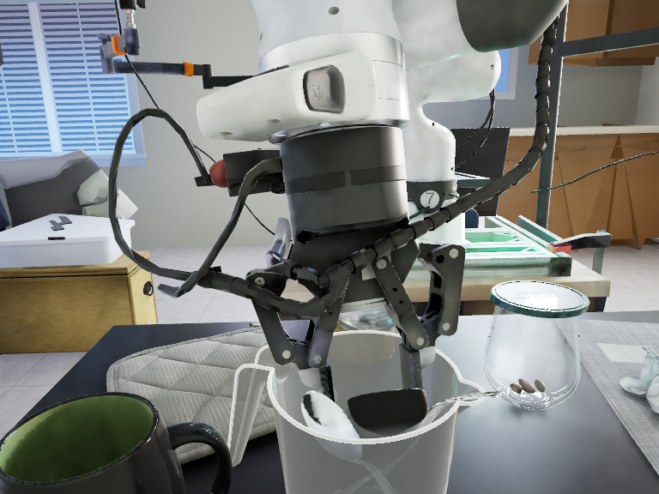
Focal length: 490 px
Q: Check the photo: how much farther is the green round lid at (548, 296) than the metal fork at (432, 411)? Roughly is fine.
A: 7 inches
Q: Estimate the camera's range to point (522, 292). Roughly is fine.
A: 19 inches
Q: Please give distance of the green round lid at (548, 296) from the metal spoon at (321, 415). Roughly is fine.
A: 12 inches
Q: What's the distance to the metal spoon at (321, 415) from the camera position? Roughly is fine.
A: 10 inches
Q: How far is it from the metal fork at (432, 411) over to point (75, 376)? Roughly is fine.
A: 18 inches
Q: Please tell me the depth of point (145, 266) as seen from the camera. Roughly is fine.
A: 12 inches
